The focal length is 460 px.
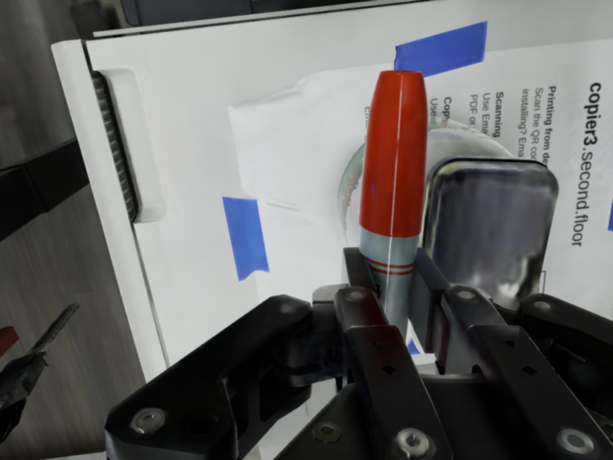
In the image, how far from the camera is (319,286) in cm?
35.6

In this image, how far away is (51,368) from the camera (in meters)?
1.525

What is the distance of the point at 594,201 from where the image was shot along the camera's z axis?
0.341 m

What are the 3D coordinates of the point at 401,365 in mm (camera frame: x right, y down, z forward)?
(19, 26, 91)

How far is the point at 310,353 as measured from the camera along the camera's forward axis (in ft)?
0.398

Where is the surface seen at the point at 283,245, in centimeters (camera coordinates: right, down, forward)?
(-1.7, 1.1, 34.3)

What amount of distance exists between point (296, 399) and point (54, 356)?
64.97 inches

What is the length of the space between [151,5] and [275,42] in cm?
20.2

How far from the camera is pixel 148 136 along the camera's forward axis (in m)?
0.328

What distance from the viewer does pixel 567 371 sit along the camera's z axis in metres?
0.126

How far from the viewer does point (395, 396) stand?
82mm

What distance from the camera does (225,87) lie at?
0.302m

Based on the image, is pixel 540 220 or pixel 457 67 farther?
pixel 457 67

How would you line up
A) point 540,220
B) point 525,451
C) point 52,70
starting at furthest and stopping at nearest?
point 52,70 → point 540,220 → point 525,451

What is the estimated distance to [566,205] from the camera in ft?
1.121

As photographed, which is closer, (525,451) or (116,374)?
(525,451)

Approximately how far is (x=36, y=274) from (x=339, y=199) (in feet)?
4.550

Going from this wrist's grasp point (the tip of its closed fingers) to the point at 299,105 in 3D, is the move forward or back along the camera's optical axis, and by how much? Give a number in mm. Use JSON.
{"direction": "forward", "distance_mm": 133}

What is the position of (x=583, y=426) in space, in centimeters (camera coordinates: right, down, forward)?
(4.5, 3.2, 7.6)

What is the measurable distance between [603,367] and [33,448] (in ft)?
6.496

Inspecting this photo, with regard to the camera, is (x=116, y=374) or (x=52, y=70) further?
(x=116, y=374)

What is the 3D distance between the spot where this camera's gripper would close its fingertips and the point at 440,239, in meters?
0.064

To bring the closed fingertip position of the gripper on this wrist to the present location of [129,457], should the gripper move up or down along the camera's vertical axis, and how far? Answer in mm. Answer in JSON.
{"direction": "down", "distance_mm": 23}

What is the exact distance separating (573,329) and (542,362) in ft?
0.090

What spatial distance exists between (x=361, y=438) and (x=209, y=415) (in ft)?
0.092

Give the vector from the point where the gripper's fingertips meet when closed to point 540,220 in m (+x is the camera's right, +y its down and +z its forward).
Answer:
(0.084, -0.020, 0.050)

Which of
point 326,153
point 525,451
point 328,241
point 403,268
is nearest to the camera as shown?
point 525,451
